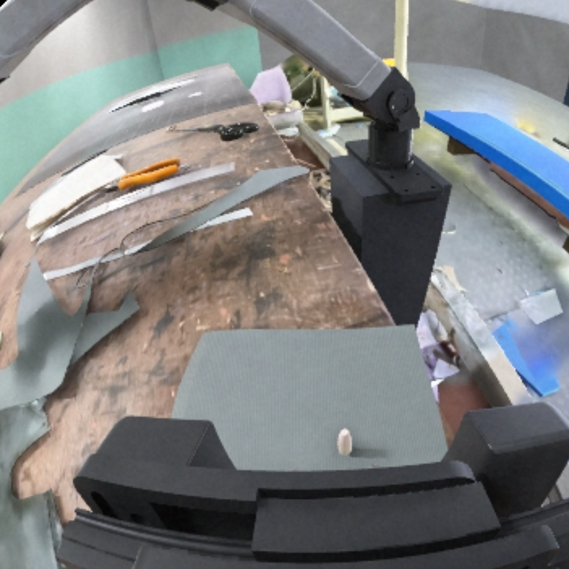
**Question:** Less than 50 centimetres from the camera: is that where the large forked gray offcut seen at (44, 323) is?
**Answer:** Yes.

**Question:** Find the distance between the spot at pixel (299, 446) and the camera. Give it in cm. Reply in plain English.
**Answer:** Somewhere near 19.2 centimetres.

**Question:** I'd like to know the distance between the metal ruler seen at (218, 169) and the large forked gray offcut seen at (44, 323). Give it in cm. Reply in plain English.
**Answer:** approx 34.5 centimetres

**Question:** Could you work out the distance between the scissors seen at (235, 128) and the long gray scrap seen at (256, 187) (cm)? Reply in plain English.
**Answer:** My estimate is 27.4 centimetres.

